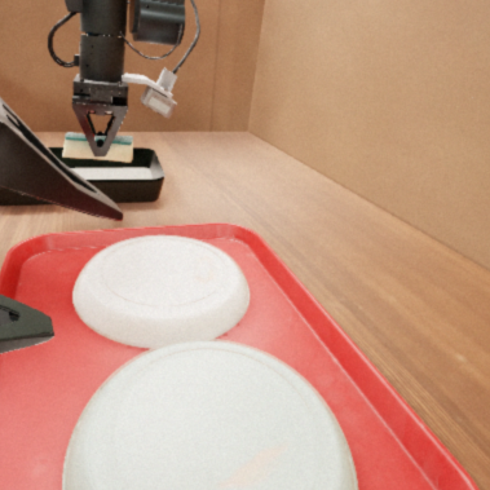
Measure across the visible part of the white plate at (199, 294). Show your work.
Physical span ≈ 16.9 cm
Edge pixels: (73, 304), (244, 276)
Span in pixels = sqrt((244 - 73)^2 + (304 - 276)^2) = 173 px
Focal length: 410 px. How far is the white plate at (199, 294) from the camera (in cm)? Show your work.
Distance = focal length * physical span / span in pixels = 410 * 16.9 / 173 = 40.1 cm
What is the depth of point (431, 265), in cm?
52.5
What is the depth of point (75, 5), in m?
0.488
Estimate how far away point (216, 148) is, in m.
1.010
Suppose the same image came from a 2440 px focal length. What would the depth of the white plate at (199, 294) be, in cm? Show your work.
Distance = focal length * physical span / span in pixels = 2440 * 16.9 / 173 = 238.4 cm
